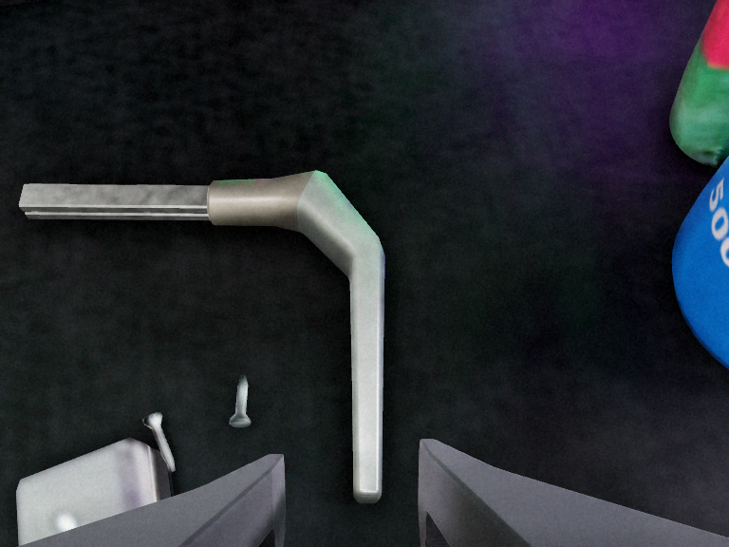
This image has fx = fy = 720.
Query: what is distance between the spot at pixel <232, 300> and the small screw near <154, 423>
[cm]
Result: approx 4 cm
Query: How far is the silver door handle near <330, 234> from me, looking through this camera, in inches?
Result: The silver door handle near <330, 234> sits about 7 in away.
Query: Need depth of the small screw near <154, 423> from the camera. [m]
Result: Maybe 0.18 m.
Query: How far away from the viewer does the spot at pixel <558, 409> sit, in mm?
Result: It's roughly 188 mm from the lens.
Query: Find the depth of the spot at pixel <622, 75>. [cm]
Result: Maybe 24 cm.
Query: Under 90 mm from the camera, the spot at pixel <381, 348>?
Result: No
